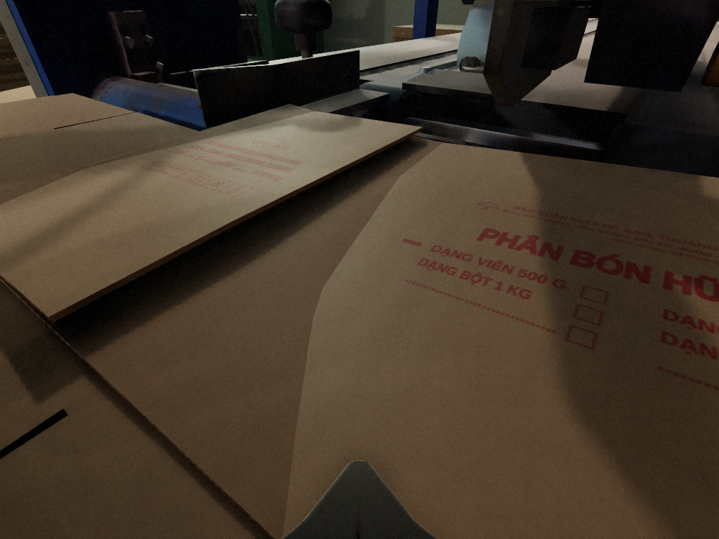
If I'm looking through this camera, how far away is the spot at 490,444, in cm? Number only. 9.8
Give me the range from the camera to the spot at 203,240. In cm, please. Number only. 16.5
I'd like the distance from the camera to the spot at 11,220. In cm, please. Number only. 18.7
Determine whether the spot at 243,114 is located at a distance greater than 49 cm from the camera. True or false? false
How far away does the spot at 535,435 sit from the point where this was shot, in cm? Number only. 9.9
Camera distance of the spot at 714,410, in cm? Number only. 10.1
